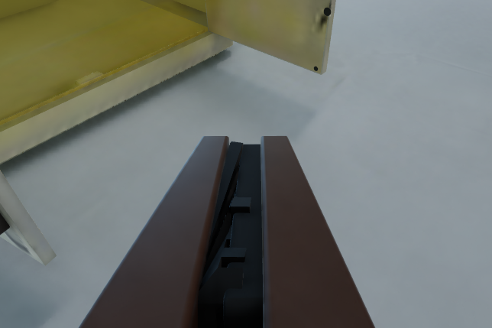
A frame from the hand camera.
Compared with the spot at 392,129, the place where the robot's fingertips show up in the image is lower.
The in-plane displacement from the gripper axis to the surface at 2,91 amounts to 19.4 centimeters to the left and 3.1 centimeters down.
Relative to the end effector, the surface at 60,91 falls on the left.
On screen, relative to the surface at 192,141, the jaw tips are lower.
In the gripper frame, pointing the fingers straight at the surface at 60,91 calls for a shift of 14.9 centimeters to the left and 3.1 centimeters down.
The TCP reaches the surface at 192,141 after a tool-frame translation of 4.9 centimeters to the left, 6.8 centimeters down and 22.9 centimeters forward.
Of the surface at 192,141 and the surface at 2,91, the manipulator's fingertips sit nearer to the surface at 192,141.
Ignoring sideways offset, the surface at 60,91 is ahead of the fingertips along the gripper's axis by 23.9 centimeters.
